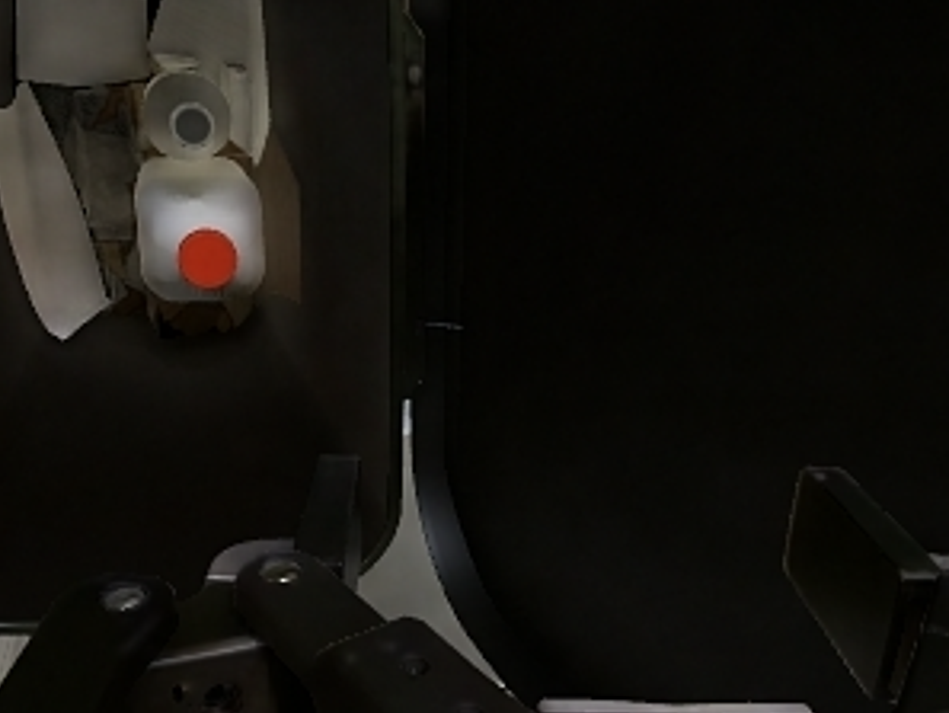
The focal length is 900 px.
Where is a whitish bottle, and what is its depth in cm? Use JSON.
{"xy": [180, 119], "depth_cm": 58.0}
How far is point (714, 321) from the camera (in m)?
0.303
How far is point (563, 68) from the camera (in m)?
0.351
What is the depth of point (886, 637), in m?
0.128
